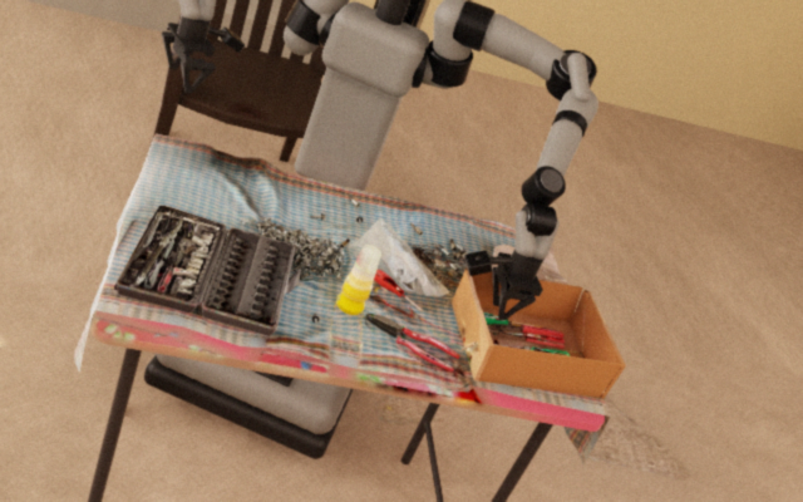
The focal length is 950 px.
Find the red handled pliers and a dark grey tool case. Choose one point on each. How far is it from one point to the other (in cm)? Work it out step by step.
Red handled pliers: pixel (393, 330), depth ≈ 170.5 cm
Dark grey tool case: pixel (257, 293), depth ≈ 162.8 cm
Difference across the image ≈ 24.2 cm
Depth difference = 170.5 - 162.8 = 7.7 cm
Straight-line distance = sqrt(difference across the image^2 + depth difference^2) = sqrt(24.2^2 + 7.7^2) = 25.4 cm
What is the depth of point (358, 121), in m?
2.053
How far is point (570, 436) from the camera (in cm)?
187.2
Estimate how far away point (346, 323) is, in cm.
169.5
